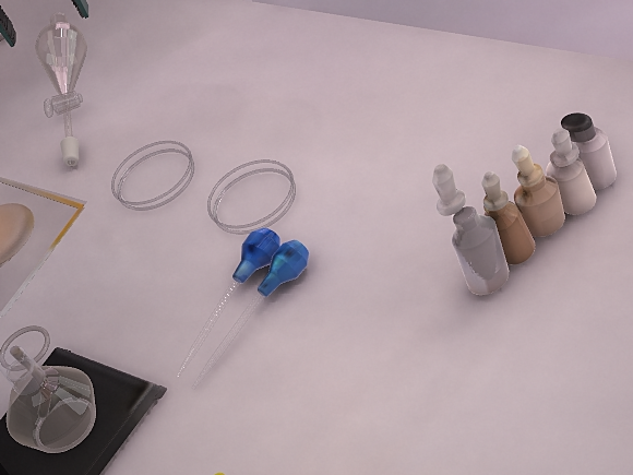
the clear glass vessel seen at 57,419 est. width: 7 cm
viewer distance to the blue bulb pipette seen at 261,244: 120 cm
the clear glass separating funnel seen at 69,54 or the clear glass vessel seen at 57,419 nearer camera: the clear glass vessel
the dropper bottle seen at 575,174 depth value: 111 cm
